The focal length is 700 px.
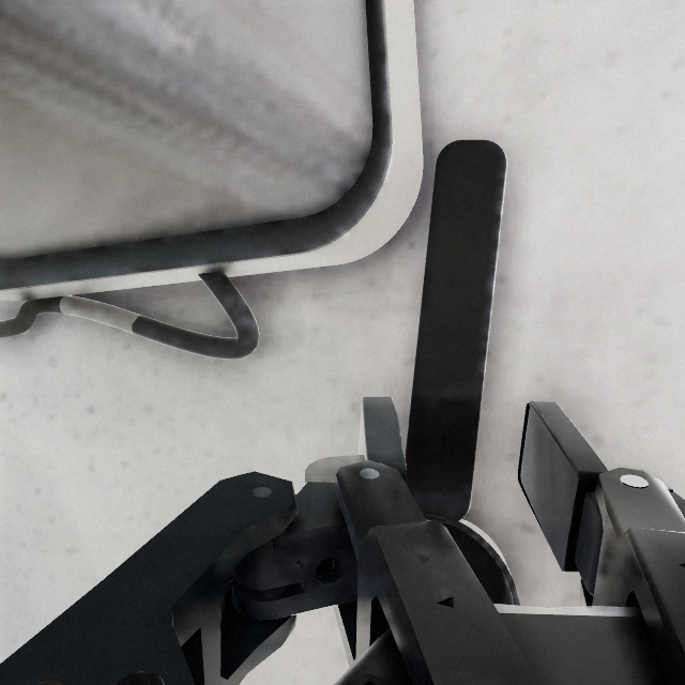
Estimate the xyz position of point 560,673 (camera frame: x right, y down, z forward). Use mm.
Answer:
(26, 39, 82)

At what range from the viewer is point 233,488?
0.379ft

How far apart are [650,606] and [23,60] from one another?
0.331 ft

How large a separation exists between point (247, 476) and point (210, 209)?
0.066 metres

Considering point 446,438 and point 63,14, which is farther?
point 446,438

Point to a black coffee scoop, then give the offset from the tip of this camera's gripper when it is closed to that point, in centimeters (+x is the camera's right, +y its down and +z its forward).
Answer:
(458, 359), offset (0.1, -1.9, 0.1)

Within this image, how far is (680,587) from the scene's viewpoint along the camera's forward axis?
0.088m

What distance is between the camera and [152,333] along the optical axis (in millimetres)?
221

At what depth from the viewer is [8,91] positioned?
0.086 meters

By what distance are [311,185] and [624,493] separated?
0.088 metres

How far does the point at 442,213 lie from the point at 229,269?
6.2 centimetres

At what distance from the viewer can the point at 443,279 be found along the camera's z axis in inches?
6.70

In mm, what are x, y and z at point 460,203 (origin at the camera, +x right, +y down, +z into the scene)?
(28, -33, 169)

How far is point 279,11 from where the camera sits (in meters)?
0.123

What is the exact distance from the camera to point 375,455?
13.3 cm

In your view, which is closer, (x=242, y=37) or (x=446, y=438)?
(x=242, y=37)

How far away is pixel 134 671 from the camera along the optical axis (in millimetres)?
77

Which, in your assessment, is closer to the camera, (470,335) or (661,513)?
(661,513)
